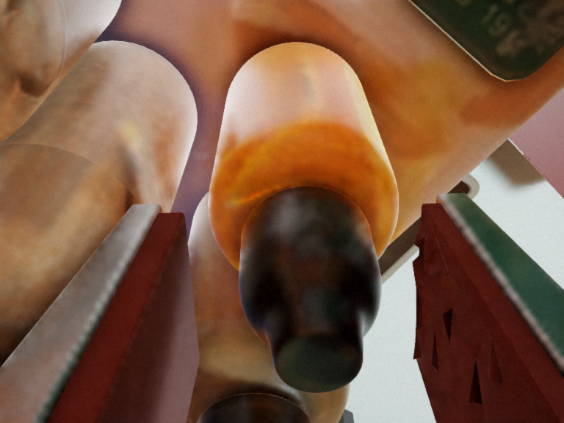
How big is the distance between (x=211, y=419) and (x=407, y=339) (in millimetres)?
1094

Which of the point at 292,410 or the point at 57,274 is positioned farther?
the point at 292,410

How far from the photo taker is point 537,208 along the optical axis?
0.982 meters

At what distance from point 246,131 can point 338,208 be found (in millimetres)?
21

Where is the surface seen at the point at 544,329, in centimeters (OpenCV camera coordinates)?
(1.9, 0.9, 4.4)

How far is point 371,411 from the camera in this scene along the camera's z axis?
1244mm

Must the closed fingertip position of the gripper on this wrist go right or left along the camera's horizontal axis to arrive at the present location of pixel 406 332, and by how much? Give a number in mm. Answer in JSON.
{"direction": "right", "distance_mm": 232}

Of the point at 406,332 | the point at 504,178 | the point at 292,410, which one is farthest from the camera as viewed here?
the point at 406,332

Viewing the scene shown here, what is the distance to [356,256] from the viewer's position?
7.4 centimetres

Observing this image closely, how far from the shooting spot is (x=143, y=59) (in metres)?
0.117

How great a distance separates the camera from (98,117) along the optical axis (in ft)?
0.304

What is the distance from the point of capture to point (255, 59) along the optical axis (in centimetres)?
12.1

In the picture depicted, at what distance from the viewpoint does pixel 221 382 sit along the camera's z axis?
0.095 meters

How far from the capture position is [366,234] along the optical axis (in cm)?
8.0

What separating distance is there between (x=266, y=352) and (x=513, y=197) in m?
0.956

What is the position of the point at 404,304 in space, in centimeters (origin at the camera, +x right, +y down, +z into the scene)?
(22.3, 16.9, 108.9)

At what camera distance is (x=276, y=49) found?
0.121 m

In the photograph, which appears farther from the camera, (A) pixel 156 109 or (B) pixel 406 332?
(B) pixel 406 332

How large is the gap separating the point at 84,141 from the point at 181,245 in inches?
1.10

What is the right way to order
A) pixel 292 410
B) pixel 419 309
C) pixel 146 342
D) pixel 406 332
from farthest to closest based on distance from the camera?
1. pixel 406 332
2. pixel 292 410
3. pixel 419 309
4. pixel 146 342

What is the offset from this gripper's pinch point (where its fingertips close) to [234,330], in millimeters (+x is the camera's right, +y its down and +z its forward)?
(-10, 10, 21)

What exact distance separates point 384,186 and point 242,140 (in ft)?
0.074

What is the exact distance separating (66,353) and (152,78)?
7.9cm

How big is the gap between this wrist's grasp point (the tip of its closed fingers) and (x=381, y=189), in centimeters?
2.2

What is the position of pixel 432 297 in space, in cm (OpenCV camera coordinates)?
(1.6, 0.9, 6.5)

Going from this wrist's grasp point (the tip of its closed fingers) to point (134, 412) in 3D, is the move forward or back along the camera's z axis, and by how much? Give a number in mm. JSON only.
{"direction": "back", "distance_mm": 29}

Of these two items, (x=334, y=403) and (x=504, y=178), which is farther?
(x=504, y=178)
